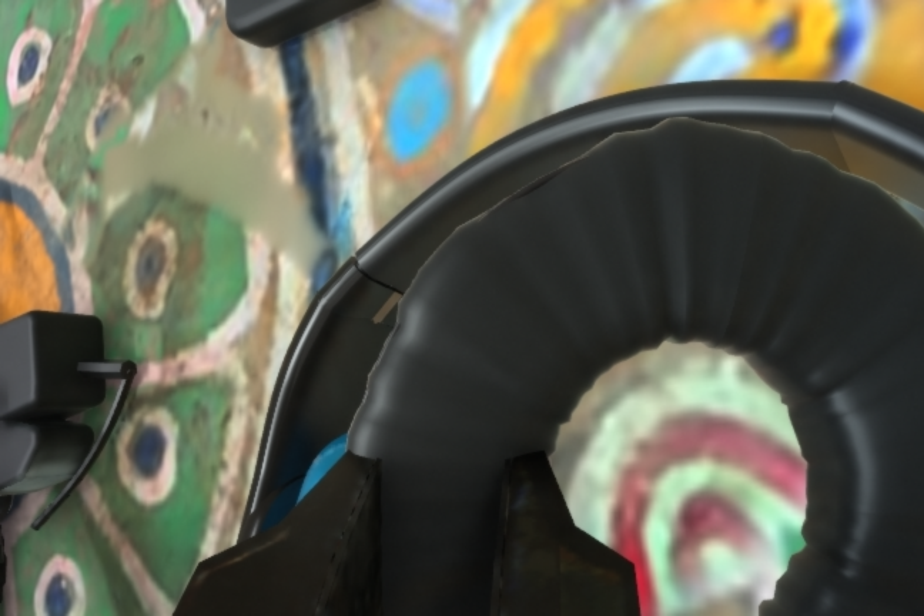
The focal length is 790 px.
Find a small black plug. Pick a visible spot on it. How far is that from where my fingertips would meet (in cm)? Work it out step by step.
Where the fingertips would meet: pixel (461, 415), depth ≈ 10.3 cm
Small black plug: pixel (72, 361), depth ≈ 26.3 cm
Ahead = object depth − fingertip depth = 26.3 − 10.3 = 16.0 cm
Right of the fingertips ≈ -14.7 cm
Down from the fingertips ≈ 0.4 cm
Distance = √(ahead² + right² + down²) = √(16.0² + (-14.7)² + 0.4²) = 21.7 cm
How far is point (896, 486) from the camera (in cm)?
8.5
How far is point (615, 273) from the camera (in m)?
0.086
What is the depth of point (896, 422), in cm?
8.5
